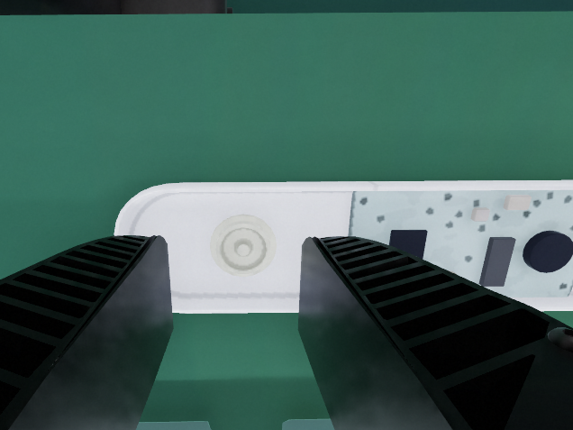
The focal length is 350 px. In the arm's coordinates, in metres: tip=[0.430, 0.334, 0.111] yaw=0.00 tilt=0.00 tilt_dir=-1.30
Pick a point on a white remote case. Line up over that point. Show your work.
White remote case: pixel (286, 208)
Going straight down, the gripper lands at: (235, 253)
Error right in the picture ~ 0.014 m
Error up in the picture ~ 0.013 m
Picture right, in the arm's axes = (cos(yaw), sin(yaw)) = (cos(0.00), sin(0.00)) = (1.000, 0.000)
Picture up, in the arm's axes = (-sin(yaw), cos(yaw)) = (0.000, 1.000)
Move = error right * picture right + error up * picture up = 0.014 * (1.000, 0.000) + 0.013 * (0.000, 1.000) = (0.014, 0.013) m
New position = tip + move = (0.430, 0.334) + (0.014, 0.013) = (0.444, 0.347) m
Length of the move = sqrt(0.014**2 + 0.013**2) = 0.019 m
Lined up before moving (within 0.02 m)? 0.019 < 0.02, so yes
